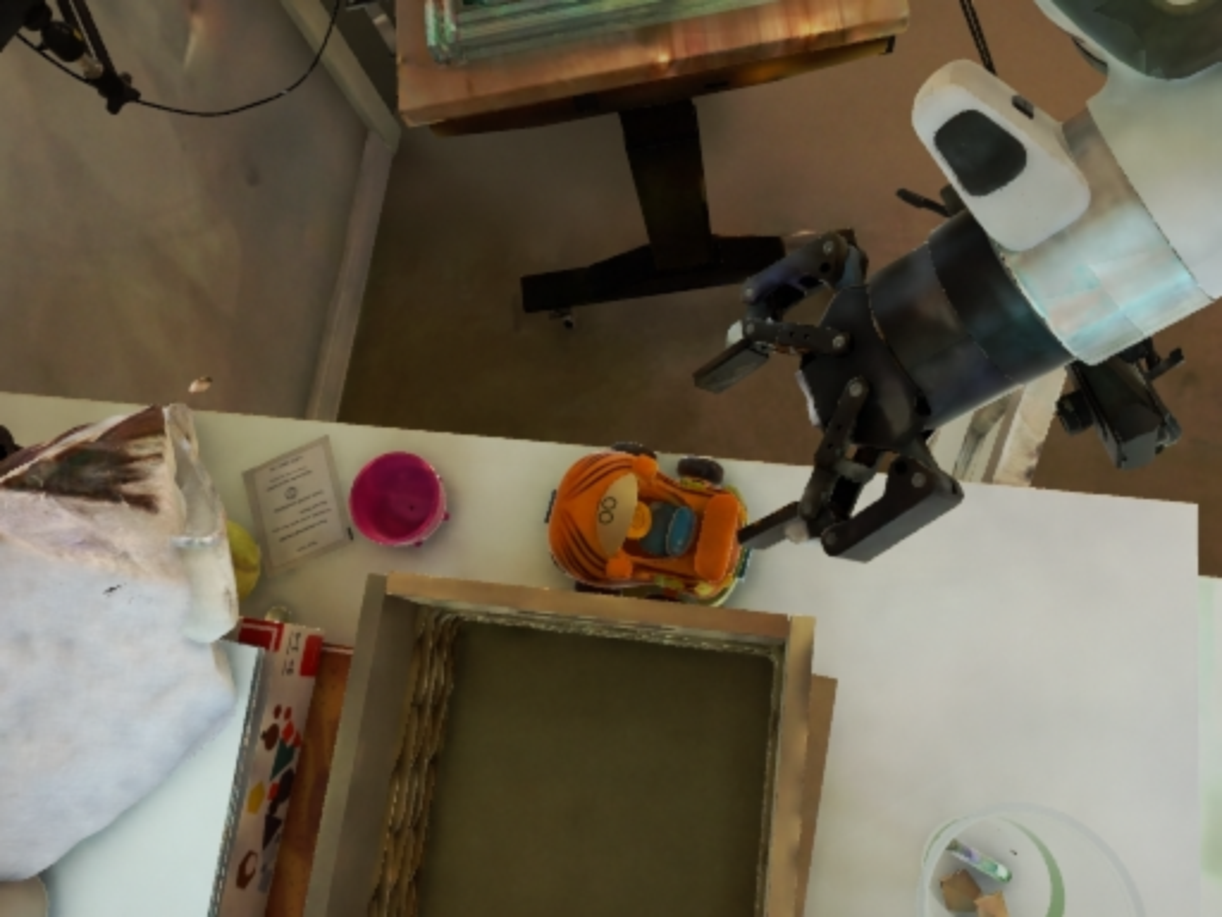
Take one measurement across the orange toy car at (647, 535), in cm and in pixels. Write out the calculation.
Real size ≈ 7.2 cm
Opposite edges: (642, 585), (656, 459)
Size in pixels = √((656 - 642)² + (585 - 459)²) = 127 px
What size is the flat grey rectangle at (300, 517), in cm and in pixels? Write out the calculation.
Real size ≈ 7.7 cm
Opposite edges: (284, 454), (311, 560)
Size in pixels = √((311 - 284)² + (560 - 454)²) = 109 px
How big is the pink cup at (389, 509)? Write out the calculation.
Real size ≈ 5.9 cm
Opposite edges: (365, 534), (431, 468)
Size in pixels = √((431 - 365)² + (534 - 468)²) = 93 px
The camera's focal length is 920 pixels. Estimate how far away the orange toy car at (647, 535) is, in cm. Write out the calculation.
Distance from the camera = focal length · real size / size in pixels = 920 · 7.2 / 127 = 52.2 cm
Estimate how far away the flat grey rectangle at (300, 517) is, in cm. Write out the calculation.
Distance from the camera = focal length · real size / size in pixels = 920 · 7.7 / 109 = 65.0 cm
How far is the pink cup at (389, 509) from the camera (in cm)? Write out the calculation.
Distance from the camera = focal length · real size / size in pixels = 920 · 5.9 / 93 = 58.4 cm
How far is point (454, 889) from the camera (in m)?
0.472
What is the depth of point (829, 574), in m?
0.551
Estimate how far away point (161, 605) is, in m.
0.435
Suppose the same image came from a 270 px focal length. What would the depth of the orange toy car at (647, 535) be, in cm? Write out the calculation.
Distance from the camera = focal length · real size / size in pixels = 270 · 7.2 / 127 = 15.3 cm
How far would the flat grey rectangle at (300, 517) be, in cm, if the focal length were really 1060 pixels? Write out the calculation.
Distance from the camera = focal length · real size / size in pixels = 1060 · 7.7 / 109 = 74.9 cm
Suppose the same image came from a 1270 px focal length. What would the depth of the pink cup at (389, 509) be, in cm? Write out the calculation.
Distance from the camera = focal length · real size / size in pixels = 1270 · 5.9 / 93 = 80.6 cm
